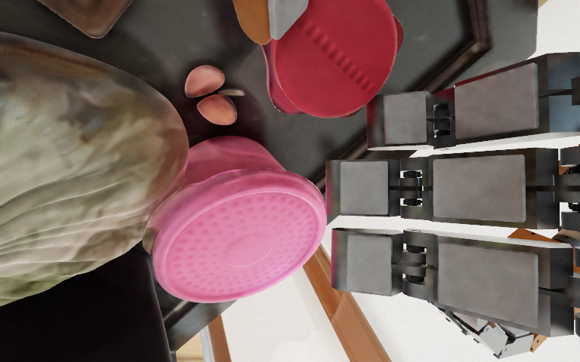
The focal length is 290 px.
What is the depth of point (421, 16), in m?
0.253
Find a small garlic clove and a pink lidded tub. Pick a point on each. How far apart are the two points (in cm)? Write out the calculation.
Small garlic clove: at (208, 77), depth ≈ 20.5 cm
Pink lidded tub: at (208, 164), depth ≈ 21.0 cm
Gap in the image plane ≈ 6.2 cm
Depth gap = 21.0 − 20.5 = 0.5 cm
Distance = √(gap in the image plane² + depth gap²) = √(6.2² + 0.5²) = 6.2 cm
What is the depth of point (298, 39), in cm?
12.8
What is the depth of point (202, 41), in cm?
20.0
